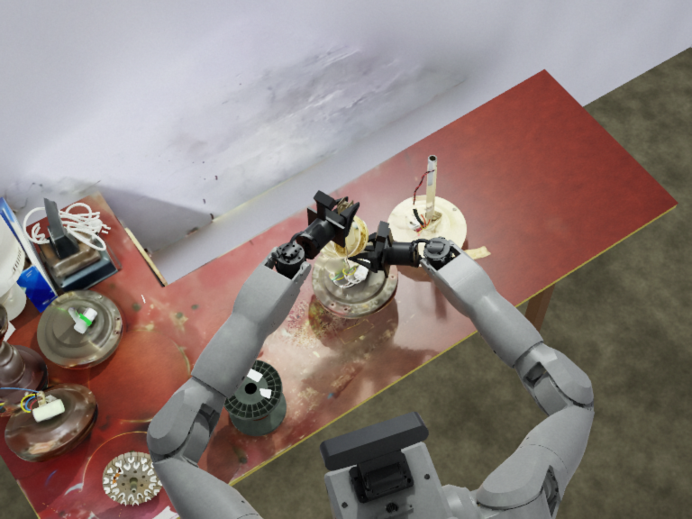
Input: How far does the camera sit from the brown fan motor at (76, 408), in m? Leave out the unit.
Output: 2.13
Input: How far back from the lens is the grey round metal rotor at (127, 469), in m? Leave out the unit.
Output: 2.06
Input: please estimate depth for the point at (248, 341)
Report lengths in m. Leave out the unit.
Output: 1.84
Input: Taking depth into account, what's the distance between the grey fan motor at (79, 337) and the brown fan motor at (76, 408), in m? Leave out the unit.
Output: 0.21
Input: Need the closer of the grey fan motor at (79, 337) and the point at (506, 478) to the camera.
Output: point at (506, 478)
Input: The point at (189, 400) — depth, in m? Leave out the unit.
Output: 1.80
